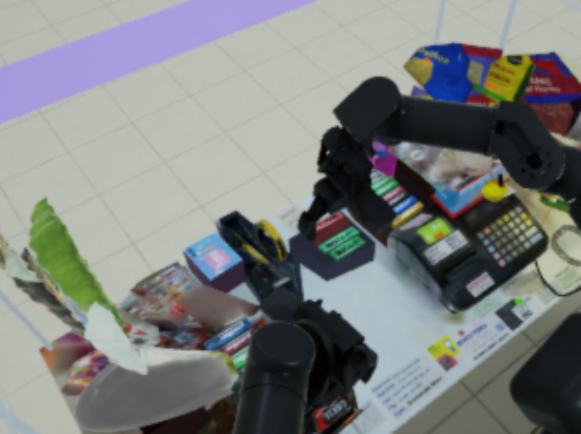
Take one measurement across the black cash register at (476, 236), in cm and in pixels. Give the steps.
Actual size ≈ 27.8 cm
Edges: (418, 280), (522, 202)
Size in pixels = √((522 − 418)² + (280 − 202)²) = 130 px
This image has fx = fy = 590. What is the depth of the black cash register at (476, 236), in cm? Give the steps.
Depth = focal length × actual size ÷ size in pixels = 590 × 27.8 ÷ 130 = 126.2 cm
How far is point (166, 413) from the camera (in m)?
0.868
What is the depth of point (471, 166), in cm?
110.5
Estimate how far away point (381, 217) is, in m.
1.012
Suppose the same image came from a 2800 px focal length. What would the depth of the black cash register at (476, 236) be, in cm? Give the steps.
Depth = focal length × actual size ÷ size in pixels = 2800 × 27.8 ÷ 130 = 598.8 cm
